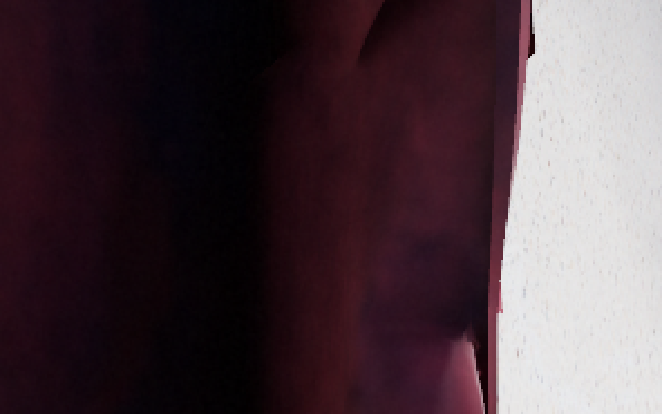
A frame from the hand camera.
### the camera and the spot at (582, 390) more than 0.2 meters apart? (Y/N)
Y.

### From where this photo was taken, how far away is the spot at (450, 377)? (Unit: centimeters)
7.8 centimeters.

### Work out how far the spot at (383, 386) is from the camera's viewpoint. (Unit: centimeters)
7.7 centimeters.

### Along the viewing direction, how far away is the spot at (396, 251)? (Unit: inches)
3.7 inches.

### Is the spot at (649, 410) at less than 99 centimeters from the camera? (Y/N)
Y.

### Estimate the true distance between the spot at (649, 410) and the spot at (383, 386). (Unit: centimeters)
43.0 centimeters.

